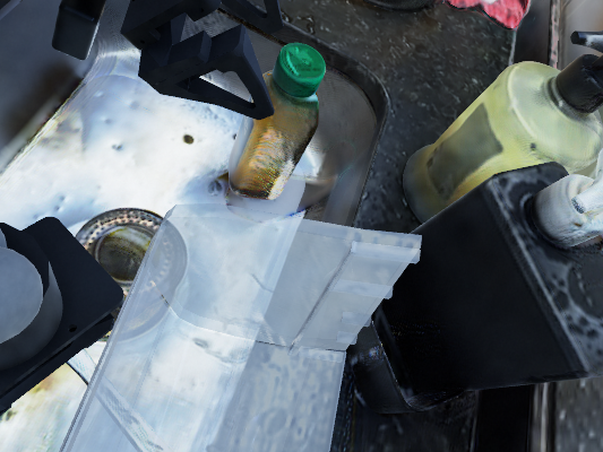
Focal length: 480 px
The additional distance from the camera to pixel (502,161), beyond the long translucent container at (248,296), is 5.9 cm.
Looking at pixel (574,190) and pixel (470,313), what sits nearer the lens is pixel (574,190).
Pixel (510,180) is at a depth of 21.5 cm.
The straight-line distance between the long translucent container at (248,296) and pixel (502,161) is 17.4 cm.
